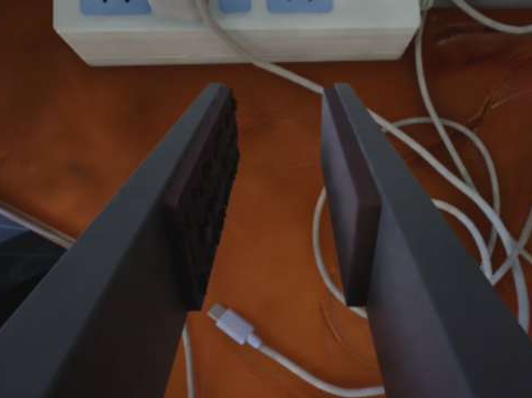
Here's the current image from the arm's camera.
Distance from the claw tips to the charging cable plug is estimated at 5.0 inches.
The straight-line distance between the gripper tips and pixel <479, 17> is 6.5 inches.
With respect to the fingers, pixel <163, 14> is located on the left.
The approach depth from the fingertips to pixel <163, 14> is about 4.5 inches.
